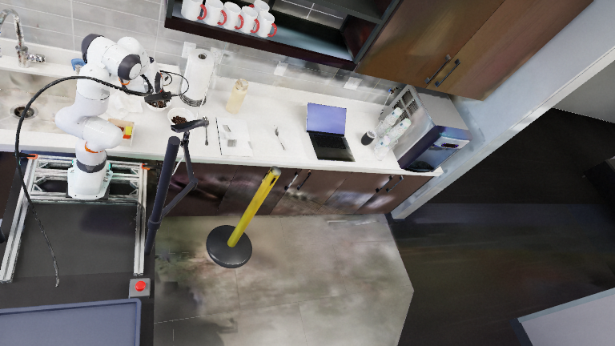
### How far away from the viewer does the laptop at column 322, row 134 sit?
261 centimetres

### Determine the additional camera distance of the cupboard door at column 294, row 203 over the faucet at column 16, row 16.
120 centimetres

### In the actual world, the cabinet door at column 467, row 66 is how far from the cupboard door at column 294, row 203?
159 centimetres

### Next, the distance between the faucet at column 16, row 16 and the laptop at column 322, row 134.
182 centimetres

